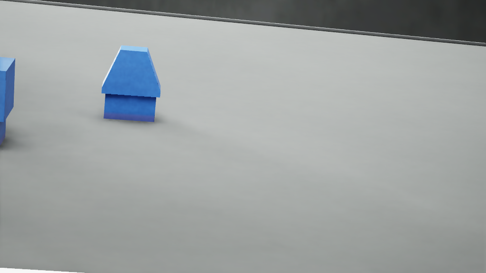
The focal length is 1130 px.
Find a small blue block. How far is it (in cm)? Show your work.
Location: (122, 89)
Opposite edges: (129, 120), (134, 46)
Size in the image = √((134 - 129)² + (120 - 46)²) = 74 px
Real size ≈ 2.7 cm
Depth = focal length · real size / size in the image = 1130 · 2.7 / 74 = 41.2 cm
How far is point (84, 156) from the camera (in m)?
0.364
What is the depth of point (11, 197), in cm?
31.8
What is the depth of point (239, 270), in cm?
28.0
